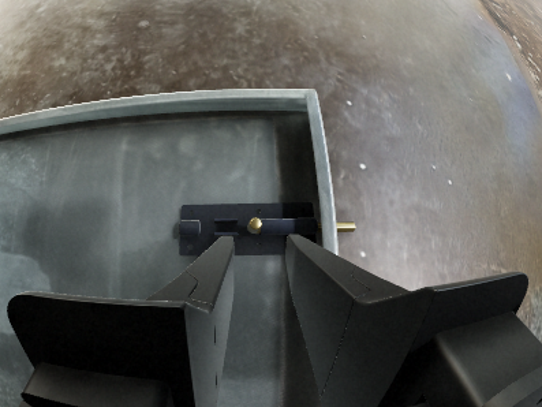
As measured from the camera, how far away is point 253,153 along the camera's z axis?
17.9 centimetres

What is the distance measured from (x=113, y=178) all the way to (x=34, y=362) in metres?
0.147

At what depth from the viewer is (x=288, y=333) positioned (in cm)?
15.3

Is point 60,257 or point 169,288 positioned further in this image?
point 60,257

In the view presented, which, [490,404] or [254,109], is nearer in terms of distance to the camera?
[490,404]

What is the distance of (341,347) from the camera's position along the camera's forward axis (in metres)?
0.065

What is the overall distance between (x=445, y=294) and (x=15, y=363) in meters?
0.218

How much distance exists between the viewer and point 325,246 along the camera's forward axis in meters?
0.141

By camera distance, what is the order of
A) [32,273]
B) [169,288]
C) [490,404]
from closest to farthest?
1. [490,404]
2. [169,288]
3. [32,273]

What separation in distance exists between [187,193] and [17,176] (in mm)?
126

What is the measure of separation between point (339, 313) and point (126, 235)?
0.432 feet

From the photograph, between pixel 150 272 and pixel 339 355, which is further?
pixel 150 272

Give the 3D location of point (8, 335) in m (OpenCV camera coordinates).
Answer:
(-0.160, 0.085, 0.125)

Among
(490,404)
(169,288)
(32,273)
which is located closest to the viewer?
(490,404)

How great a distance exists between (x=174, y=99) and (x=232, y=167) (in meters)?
0.052

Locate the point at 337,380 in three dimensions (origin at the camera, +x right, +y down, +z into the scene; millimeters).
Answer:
(18, 43, 65)

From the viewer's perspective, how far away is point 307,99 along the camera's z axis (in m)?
0.165

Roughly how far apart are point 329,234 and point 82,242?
0.450 feet

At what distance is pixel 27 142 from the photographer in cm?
16.1

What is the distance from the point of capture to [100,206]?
0.516 ft

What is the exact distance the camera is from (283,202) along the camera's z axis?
0.170 m

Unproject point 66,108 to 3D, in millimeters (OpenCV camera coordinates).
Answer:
(-121, -59, 146)

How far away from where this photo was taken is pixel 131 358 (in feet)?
0.115
